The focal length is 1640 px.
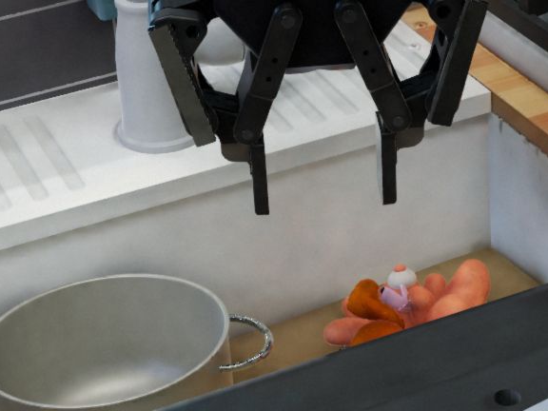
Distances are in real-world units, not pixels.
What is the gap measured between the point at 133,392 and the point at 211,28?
0.183 meters

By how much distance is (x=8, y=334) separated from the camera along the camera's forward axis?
0.775m

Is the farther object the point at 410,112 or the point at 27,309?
the point at 27,309

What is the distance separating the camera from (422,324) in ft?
1.372

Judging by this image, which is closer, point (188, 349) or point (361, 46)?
point (361, 46)

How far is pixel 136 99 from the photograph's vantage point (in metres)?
0.803

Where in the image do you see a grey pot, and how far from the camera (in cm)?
(74, 349), 80.6 cm

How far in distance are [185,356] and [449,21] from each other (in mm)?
226

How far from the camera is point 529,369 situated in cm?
37.7

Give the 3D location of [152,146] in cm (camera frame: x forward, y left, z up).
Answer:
(81.1, 6.0, 2.9)

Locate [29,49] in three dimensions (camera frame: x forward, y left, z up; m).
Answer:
(0.855, 0.127, 0.081)

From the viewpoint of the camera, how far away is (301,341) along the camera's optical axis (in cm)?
83.7

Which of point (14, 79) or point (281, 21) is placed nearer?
point (281, 21)

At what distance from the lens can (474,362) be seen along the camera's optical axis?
0.403 meters

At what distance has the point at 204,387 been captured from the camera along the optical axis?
2.361 ft

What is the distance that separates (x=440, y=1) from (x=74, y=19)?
0.252 meters

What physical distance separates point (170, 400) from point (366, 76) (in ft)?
0.532

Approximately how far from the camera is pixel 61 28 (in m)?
0.857
